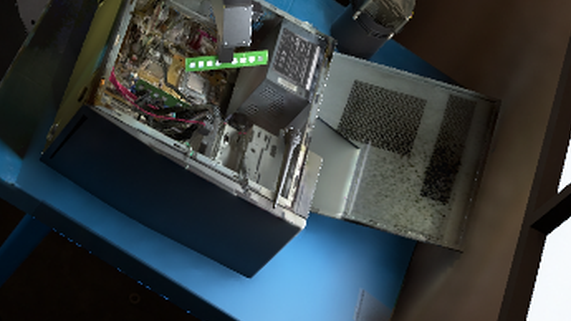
the point at x=249, y=222 camera depth - 9.9 feet
estimated depth of the point at x=434, y=52 - 13.2 feet
the point at x=459, y=245 camera distance - 10.4 feet
3D distance between the point at x=249, y=222 and the point at x=318, y=7 - 2.1 feet
depth reading for the point at x=318, y=7 - 11.5 feet
the point at x=108, y=285 vs the point at x=119, y=76 nearer - The point at x=119, y=76
